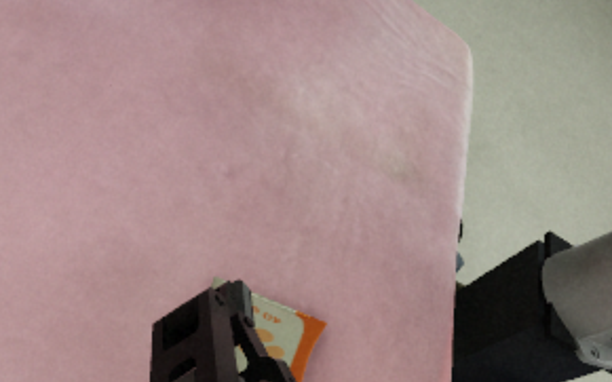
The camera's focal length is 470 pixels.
pixel (511, 368) distance to camera (m) = 0.610
more distant of pixel (226, 321) / pixel (518, 338) = pixel (518, 338)
pixel (300, 359) distance to camera (m) = 0.358
farther one between pixel (163, 347) and pixel (520, 307) = pixel (520, 307)
